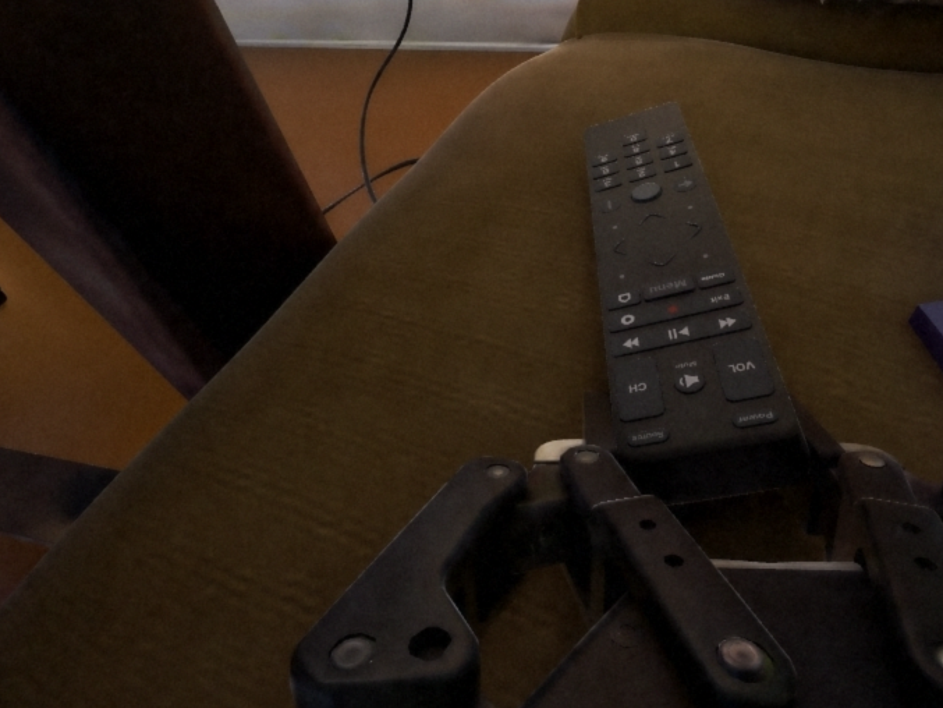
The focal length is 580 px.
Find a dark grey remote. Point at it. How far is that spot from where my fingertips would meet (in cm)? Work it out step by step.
Where the fingertips would meet: at (683, 420), depth: about 17.0 cm
Dark grey remote: at (679, 406), depth: about 14.4 cm
Forward = object depth - fingertip depth = 14.4 - 17.0 = -2.6 cm
Right of the fingertips: about -0.7 cm
Down from the fingertips: about -0.7 cm
Distance = sqrt(forward^2 + right^2 + down^2) = sqrt((-2.6)^2 + (-0.7)^2 + (-0.7)^2) = 2.8 cm
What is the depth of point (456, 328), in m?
0.209
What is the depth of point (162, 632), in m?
0.153
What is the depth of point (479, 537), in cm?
10.3
